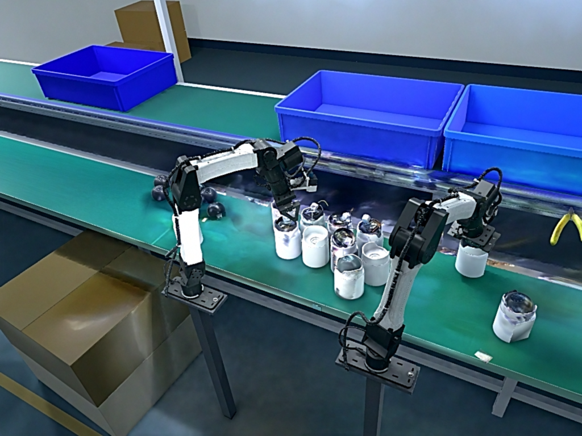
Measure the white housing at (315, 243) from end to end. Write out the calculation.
Physical span ≈ 14.3 cm
Endpoints: (315, 225), (315, 267)
Span in pixels = 267 − 225 = 42 px
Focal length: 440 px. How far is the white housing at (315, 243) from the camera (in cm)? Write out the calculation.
Depth = focal length × physical span ÷ span in pixels = 440 × 14.3 ÷ 42 = 149.8 cm
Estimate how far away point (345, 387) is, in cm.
194.5
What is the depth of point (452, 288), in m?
1.375
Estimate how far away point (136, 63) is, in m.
2.367
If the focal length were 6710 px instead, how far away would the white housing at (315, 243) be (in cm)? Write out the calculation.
Depth = focal length × physical span ÷ span in pixels = 6710 × 14.3 ÷ 42 = 2284.6 cm
